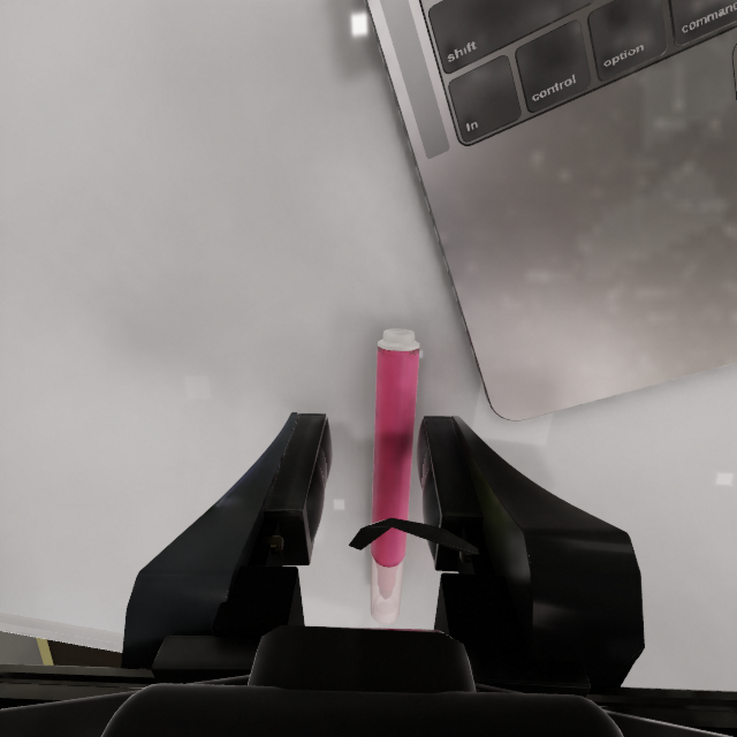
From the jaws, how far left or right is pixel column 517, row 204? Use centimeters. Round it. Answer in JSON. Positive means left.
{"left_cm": -4}
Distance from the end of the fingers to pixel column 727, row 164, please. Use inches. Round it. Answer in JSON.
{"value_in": 5}
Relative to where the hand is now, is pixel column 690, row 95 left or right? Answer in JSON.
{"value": "right"}
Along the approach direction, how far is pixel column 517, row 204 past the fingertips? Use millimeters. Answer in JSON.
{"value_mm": 13}
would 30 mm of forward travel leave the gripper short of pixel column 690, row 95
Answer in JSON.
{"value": false}
